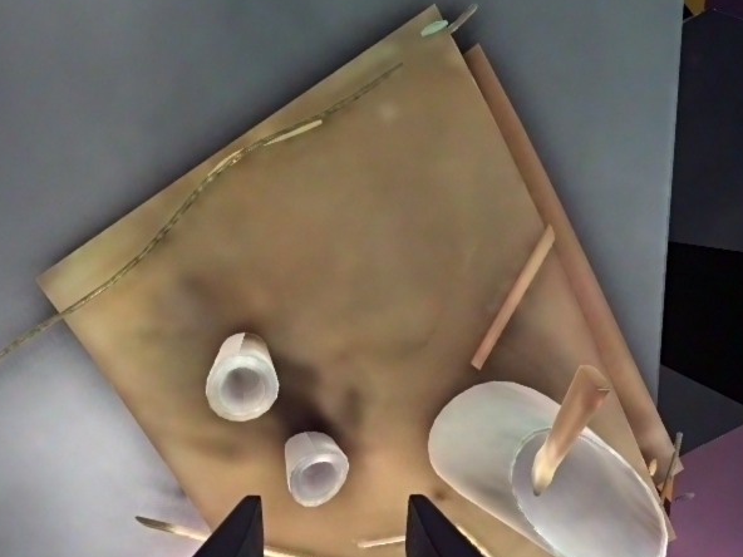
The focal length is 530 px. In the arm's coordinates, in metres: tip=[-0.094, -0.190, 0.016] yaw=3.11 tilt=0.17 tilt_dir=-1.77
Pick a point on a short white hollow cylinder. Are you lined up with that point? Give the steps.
Short white hollow cylinder: pixel (232, 376)
Spot straight below the gripper: (327, 412)
Gap right in the picture ≈ -0.024 m
Gap up in the picture ≈ 0.020 m
Picture right, in the arm's axes = (cos(yaw), sin(yaw)) = (cos(3.11), sin(3.11)) = (-1.000, 0.032)
Picture up, in the arm's axes = (-sin(yaw), cos(yaw)) = (-0.032, -1.000)
Move = gap right × picture right + gap up × picture up = -0.024 × (-1.000, 0.032) + 0.020 × (-0.032, -1.000) = (0.023, -0.021) m
New position = tip + move = (-0.094, -0.190) + (0.023, -0.021) = (-0.071, -0.211) m
Distance to move = √(0.023² + (-0.021)²) = 0.031 m
Lined up (within 0.02 m)? 0.031 ≥ 0.02, so no
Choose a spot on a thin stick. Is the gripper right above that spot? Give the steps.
Thin stick: pixel (502, 315)
Spot straight below the gripper: (327, 412)
Gap right in the picture ≈ 0.048 m
Gap up in the picture ≈ 0.030 m
Picture right, in the arm's axes = (cos(yaw), sin(yaw)) = (cos(3.11), sin(3.11)) = (-1.000, 0.032)
Picture up, in the arm's axes = (-sin(yaw), cos(yaw)) = (-0.032, -1.000)
Move = gap right × picture right + gap up × picture up = 0.048 × (-1.000, 0.032) + 0.030 × (-0.032, -1.000) = (-0.049, -0.028) m
New position = tip + move = (-0.094, -0.190) + (-0.049, -0.028) = (-0.143, -0.218) m
Distance to move = √((-0.049)² + (-0.028)²) = 0.056 m
Lined up (within 0.02 m)? 0.056 ≥ 0.02, so no
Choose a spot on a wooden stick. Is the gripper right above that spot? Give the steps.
Wooden stick: pixel (549, 459)
Spot straight below the gripper: (327, 412)
Gap right in the picture ≈ 0.044 m
Gap up in the picture ≈ 0.009 m (measured in the arm's xy plane; from this camera angle, the point appears below the landing spot)
Picture right, in the arm's axes = (cos(yaw), sin(yaw)) = (cos(3.11), sin(3.11)) = (-1.000, 0.032)
Picture up, in the arm's axes = (-sin(yaw), cos(yaw)) = (-0.032, -1.000)
Move = gap right × picture right + gap up × picture up = 0.044 × (-1.000, 0.032) + 0.009 × (-0.032, -1.000) = (-0.044, -0.008) m
New position = tip + move = (-0.094, -0.190) + (-0.044, -0.008) = (-0.138, -0.198) m
Distance to move = √((-0.044)² + (-0.008)²) = 0.045 m
Lined up (within 0.02 m)? 0.045 ≥ 0.02, so no
